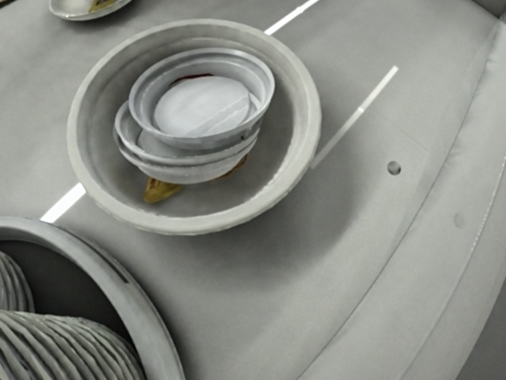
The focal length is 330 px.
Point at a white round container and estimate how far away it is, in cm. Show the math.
Position in the image: (187, 125)
Endpoints: (130, 111), (274, 87)
Size in pixels = √((274 − 130)² + (111 − 87)²) = 146 px
Actual size ≈ 9.2 cm
Depth = focal length × actual size / size in pixels = 330 × 9.2 / 146 = 20.8 cm
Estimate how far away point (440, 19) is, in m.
0.322
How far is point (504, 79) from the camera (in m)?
0.181
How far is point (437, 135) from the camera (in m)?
0.241
